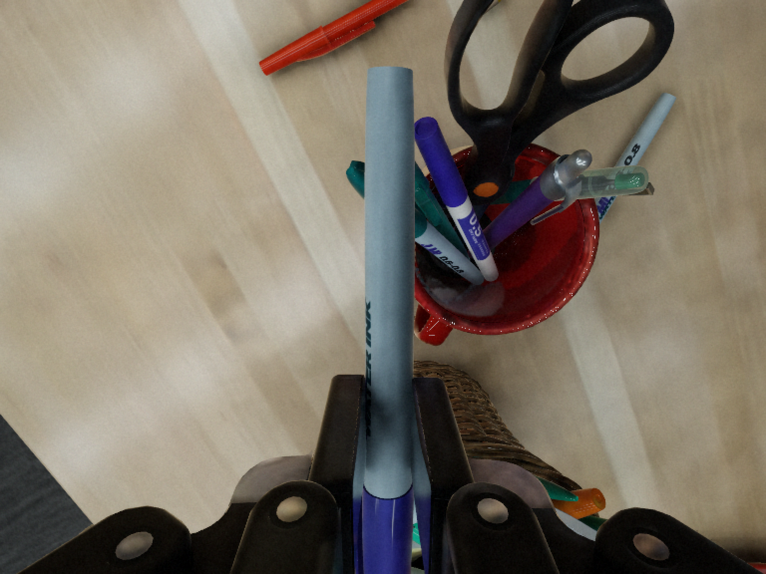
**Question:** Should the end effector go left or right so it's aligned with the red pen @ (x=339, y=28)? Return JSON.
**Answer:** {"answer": "left"}

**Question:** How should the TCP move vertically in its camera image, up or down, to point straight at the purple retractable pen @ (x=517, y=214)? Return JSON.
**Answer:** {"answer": "up"}

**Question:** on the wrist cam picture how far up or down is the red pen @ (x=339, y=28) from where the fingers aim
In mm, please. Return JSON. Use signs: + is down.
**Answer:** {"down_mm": -116}

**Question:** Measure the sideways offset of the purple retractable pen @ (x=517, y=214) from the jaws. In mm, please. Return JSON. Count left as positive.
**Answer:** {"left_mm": -58}

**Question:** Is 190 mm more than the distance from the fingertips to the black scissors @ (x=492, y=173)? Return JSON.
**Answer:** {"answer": true}

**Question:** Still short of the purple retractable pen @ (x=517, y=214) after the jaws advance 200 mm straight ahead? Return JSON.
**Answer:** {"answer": false}

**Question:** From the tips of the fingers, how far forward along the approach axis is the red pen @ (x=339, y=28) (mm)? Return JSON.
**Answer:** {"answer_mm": 185}

